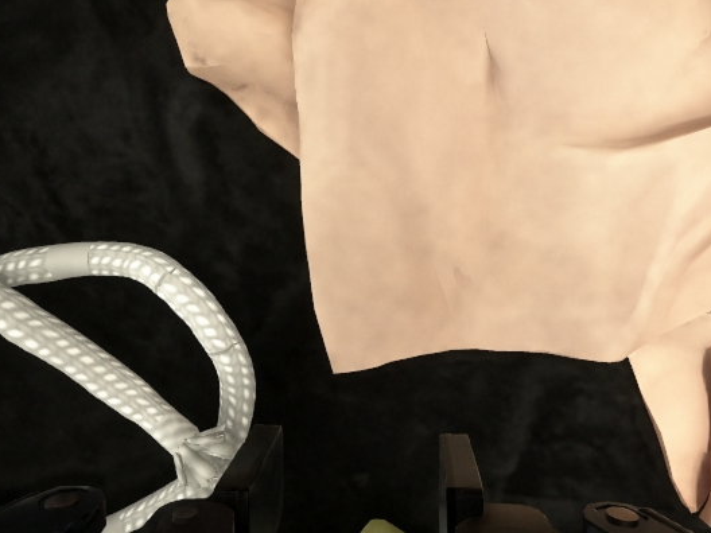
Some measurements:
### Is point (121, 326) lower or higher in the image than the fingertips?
Higher

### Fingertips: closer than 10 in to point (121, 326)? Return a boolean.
True

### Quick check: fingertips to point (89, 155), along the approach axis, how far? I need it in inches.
Roughly 3.0 in

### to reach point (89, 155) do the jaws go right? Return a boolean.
False

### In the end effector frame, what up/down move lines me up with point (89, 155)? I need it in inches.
3.4 in up

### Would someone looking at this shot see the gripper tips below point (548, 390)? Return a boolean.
True

